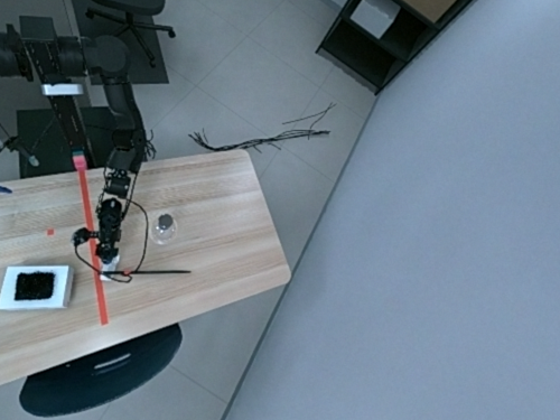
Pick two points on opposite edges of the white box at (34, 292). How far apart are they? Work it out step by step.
True size ≈ 11.7 cm
Endpoints: (34, 266), (35, 308)
Size in pixels = √((35 − 34)² + (308 − 266)²) = 42 px
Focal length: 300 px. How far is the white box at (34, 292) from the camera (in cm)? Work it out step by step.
Depth = focal length × true size ÷ size in pixels = 300 × 11.7 ÷ 42 = 83.6 cm
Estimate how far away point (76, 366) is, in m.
0.965
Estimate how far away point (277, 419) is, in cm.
110.5
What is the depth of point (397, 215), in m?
1.238
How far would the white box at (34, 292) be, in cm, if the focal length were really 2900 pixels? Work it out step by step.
Depth = focal length × true size ÷ size in pixels = 2900 × 11.7 ÷ 42 = 807.9 cm
